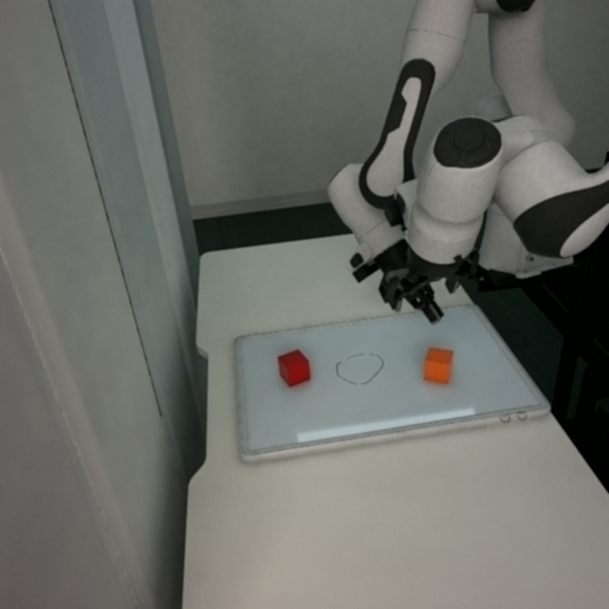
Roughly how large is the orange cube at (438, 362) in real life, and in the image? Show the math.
Physical span: about 7.0 cm
Edge pixels: (435, 382), (441, 348)
Span in pixels = sqrt((441 - 435)^2 + (382 - 348)^2) = 35 px
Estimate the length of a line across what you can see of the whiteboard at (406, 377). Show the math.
Physical span: about 59.0 cm
Edge pixels: (236, 400), (518, 362)
Span in pixels = sqrt((518 - 236)^2 + (400 - 362)^2) = 285 px
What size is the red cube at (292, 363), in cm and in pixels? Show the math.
Physical span: about 6.9 cm
Edge pixels: (288, 352), (300, 383)
Span in pixels = sqrt((300 - 288)^2 + (383 - 352)^2) = 33 px
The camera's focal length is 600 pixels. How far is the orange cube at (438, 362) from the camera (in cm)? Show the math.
Distance = focal length * physical span / span in pixels = 600 * 7.0 / 35 = 120.0 cm
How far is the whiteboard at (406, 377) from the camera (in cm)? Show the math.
Distance = focal length * physical span / span in pixels = 600 * 59.0 / 285 = 124.2 cm
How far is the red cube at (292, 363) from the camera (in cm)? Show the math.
Distance = focal length * physical span / span in pixels = 600 * 6.9 / 33 = 125.5 cm
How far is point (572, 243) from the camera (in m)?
0.65
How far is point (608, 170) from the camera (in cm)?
63.6
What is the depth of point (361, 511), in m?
0.98
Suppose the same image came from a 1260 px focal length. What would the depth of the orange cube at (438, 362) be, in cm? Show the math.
Distance = focal length * physical span / span in pixels = 1260 * 7.0 / 35 = 252.0 cm
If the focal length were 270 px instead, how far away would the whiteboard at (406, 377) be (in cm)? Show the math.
Distance = focal length * physical span / span in pixels = 270 * 59.0 / 285 = 55.9 cm
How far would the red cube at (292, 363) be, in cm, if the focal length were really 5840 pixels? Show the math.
Distance = focal length * physical span / span in pixels = 5840 * 6.9 / 33 = 1221.1 cm
